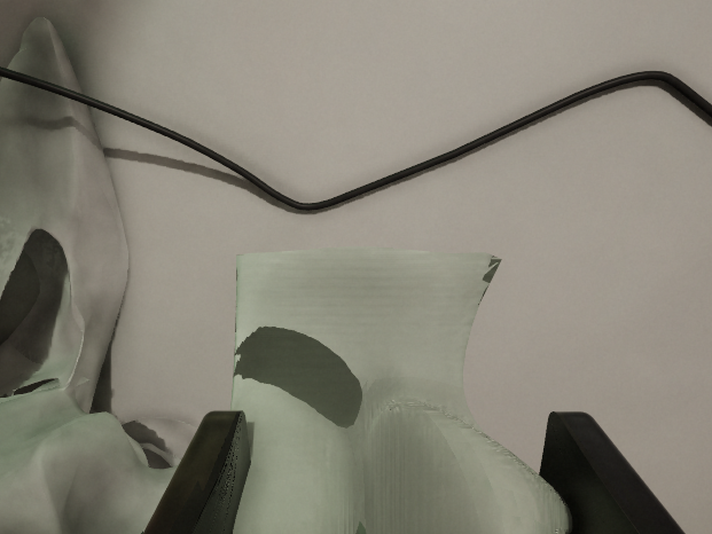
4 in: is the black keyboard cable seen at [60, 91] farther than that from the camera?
yes
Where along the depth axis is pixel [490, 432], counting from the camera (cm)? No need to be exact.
around 26 cm
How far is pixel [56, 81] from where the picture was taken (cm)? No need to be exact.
around 21 cm
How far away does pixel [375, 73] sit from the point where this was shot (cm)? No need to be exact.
around 21 cm
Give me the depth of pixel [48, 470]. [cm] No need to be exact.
around 16 cm
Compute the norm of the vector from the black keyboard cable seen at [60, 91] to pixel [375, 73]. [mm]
around 136 mm
